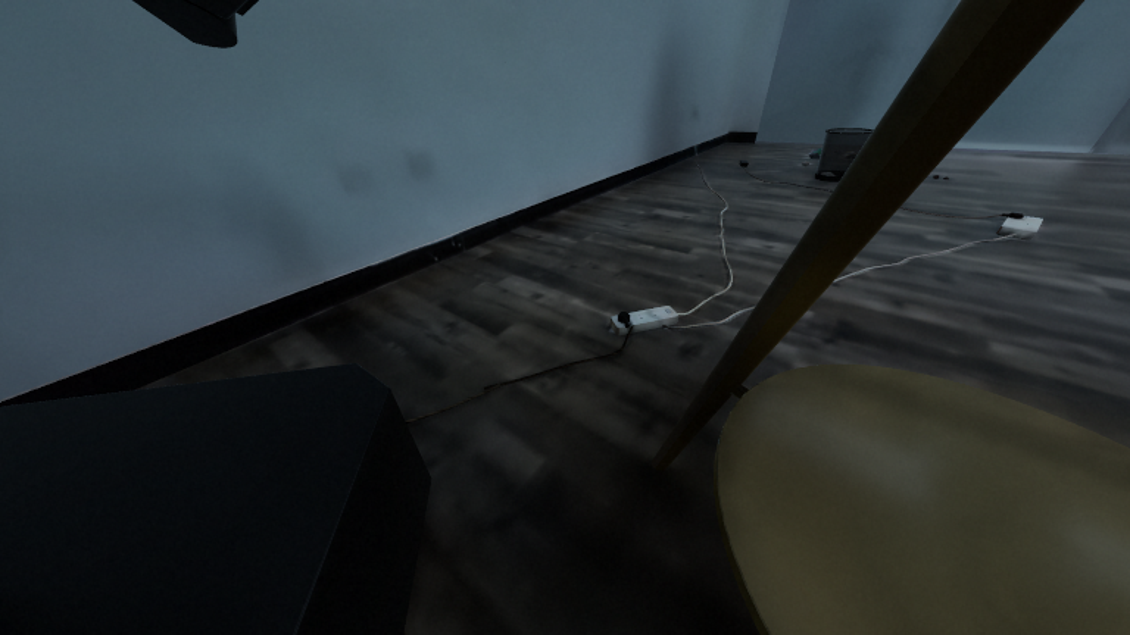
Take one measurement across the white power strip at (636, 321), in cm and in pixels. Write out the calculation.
Physical size ~ 18.6 cm
Edge pixels: (610, 326), (676, 314)
Apparent size = sqrt((676 - 610)**2 + (326 - 314)**2) = 67 px
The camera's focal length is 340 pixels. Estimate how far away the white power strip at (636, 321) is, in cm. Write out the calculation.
Depth = focal length * physical size / apparent size = 340 * 18.6 / 67 = 94.4 cm
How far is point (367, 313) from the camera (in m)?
1.06
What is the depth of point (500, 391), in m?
0.76
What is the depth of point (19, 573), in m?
0.27
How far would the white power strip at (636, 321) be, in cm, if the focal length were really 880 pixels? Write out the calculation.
Depth = focal length * physical size / apparent size = 880 * 18.6 / 67 = 244.3 cm
